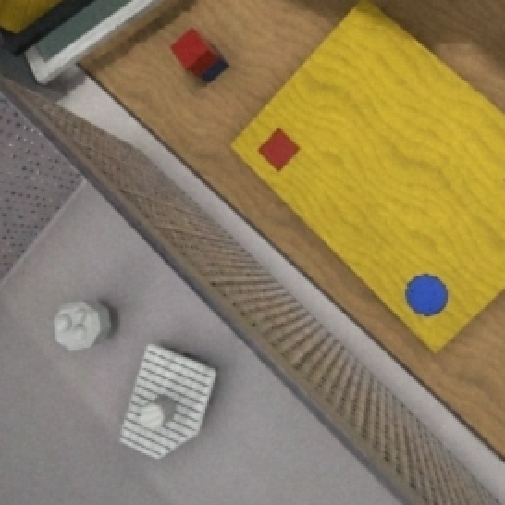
How wide does the hand have to open to take the grooved grey plate? (in inches) Reply in plain English. Answer: About 1.7 in across.
how far away is the red-blue square block near (200, 52) from the camera in this shot
(in inches) Reply in plain English. Answer: Around 11.0 in.
Distance from the grooved grey plate near (178, 387) to the yellow board near (361, 102)? (in inches) Reply in plain English. Answer: The distance is about 7.3 in.
depth of the grey octagonal block near (95, 326)
(in inches) Reply in plain English. Answer: Somewhere near 11.2 in.
